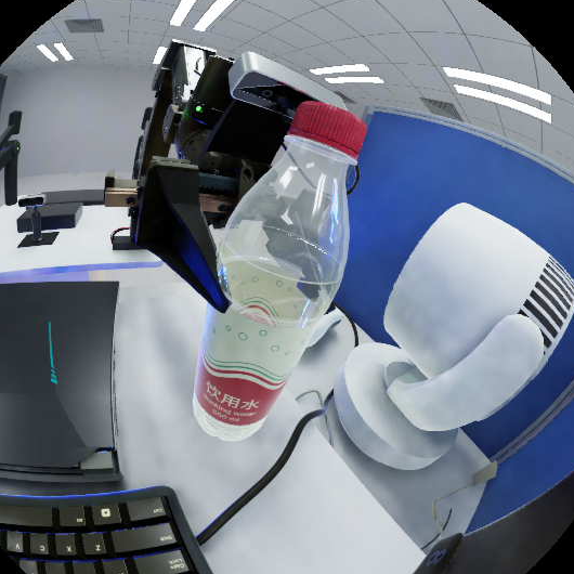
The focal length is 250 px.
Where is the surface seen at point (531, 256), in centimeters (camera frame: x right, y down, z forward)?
(20.6, -3.1, 14.2)

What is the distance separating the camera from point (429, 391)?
0.179 meters

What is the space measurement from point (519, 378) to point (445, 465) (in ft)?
0.836

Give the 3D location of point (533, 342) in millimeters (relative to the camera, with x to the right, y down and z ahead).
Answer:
(161, 31, 105)

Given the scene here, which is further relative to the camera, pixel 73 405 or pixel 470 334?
pixel 470 334

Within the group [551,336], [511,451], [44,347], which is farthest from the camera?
[511,451]

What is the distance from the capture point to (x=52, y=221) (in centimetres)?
47.1

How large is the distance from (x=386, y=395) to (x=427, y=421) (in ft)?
0.254

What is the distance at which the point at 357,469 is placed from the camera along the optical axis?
231mm

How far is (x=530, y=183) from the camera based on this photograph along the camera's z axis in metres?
0.231

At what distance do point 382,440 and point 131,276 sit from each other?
191.2 cm

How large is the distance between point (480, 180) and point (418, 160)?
0.121 metres

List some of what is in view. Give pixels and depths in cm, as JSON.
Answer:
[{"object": "black laptop", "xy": [17, 398], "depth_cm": 9.2}, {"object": "clear water bottle", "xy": [301, 266], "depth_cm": 9.8}, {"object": "white fan", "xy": [479, 325], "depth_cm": 15.5}]

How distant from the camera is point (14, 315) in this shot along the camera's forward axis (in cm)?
14.6

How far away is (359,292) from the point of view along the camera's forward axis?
1.680 feet

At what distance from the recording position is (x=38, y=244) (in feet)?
1.314

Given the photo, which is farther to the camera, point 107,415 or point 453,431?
point 453,431

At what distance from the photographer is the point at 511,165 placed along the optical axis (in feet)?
0.817
